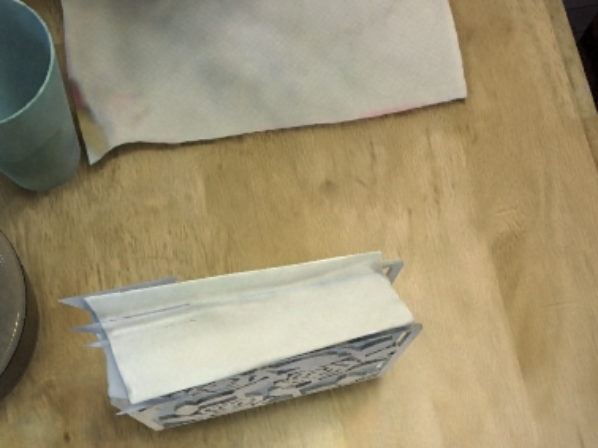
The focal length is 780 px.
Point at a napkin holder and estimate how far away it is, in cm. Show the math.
Pixel: (230, 317)
Edges: (107, 362), (401, 302)
Size in pixels = sqrt((401 - 107)**2 + (362 - 302)**2) = 300 px
Physical size ~ 14.1 cm
Depth = focal length * physical size / size in pixels = 780 * 14.1 / 300 = 36.7 cm
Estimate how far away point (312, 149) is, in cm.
57.7
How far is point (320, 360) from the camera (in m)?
0.406
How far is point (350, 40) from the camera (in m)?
0.594
